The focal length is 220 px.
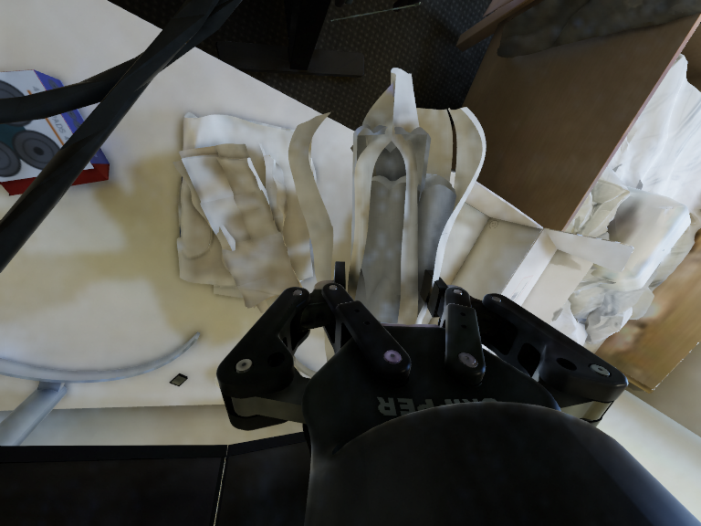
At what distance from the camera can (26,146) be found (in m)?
0.289

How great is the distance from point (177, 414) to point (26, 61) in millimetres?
688

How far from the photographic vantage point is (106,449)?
1.039 feet

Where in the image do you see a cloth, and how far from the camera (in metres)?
[385, 178], 0.163 metres

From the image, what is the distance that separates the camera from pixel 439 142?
0.186 m

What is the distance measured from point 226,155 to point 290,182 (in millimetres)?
110

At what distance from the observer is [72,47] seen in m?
0.297

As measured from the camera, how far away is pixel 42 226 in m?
0.353

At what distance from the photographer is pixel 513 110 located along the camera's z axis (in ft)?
2.918

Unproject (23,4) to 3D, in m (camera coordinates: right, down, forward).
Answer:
(-0.399, -0.315, 0.273)

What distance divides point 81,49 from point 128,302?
1.283 feet

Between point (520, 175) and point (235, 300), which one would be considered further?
point (520, 175)

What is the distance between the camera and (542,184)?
735mm

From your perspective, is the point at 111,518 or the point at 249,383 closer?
the point at 249,383

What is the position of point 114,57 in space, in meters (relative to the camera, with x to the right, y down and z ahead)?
(-0.328, -0.285, 0.311)

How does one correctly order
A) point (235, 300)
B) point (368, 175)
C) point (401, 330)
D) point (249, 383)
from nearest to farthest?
point (249, 383) → point (401, 330) → point (368, 175) → point (235, 300)

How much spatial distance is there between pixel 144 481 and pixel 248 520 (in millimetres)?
155

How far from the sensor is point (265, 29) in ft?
3.331
